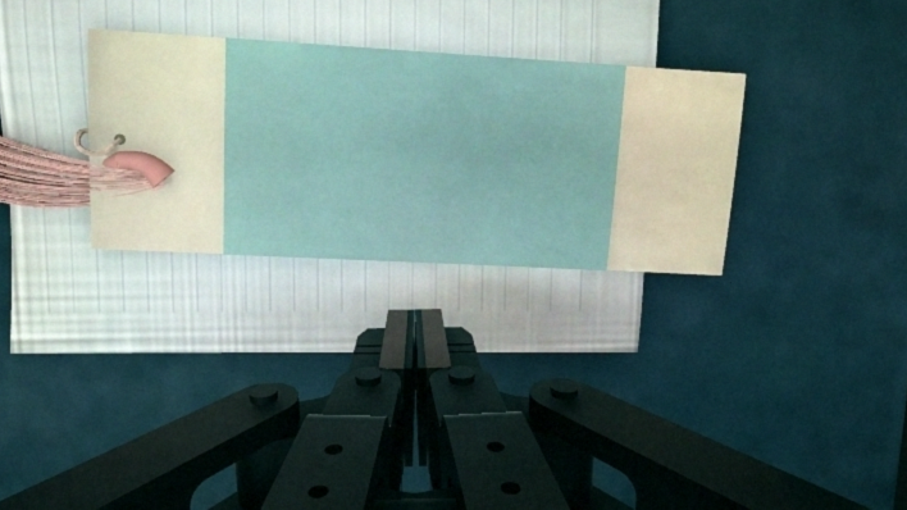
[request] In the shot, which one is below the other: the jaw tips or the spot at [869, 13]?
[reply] the jaw tips
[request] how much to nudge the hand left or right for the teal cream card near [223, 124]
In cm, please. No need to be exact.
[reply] left 6 cm
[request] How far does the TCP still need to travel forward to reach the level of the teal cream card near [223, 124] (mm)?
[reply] roughly 57 mm
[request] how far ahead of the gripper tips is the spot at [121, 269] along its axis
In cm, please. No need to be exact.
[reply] roughly 5 cm
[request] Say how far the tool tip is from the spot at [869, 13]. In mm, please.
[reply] roughly 201 mm
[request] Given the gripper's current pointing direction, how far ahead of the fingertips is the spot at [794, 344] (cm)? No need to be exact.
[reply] roughly 6 cm
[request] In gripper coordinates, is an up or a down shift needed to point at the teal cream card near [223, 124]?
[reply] up
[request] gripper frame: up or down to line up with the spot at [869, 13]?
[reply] up
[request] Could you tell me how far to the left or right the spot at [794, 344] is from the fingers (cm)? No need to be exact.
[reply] right 14 cm
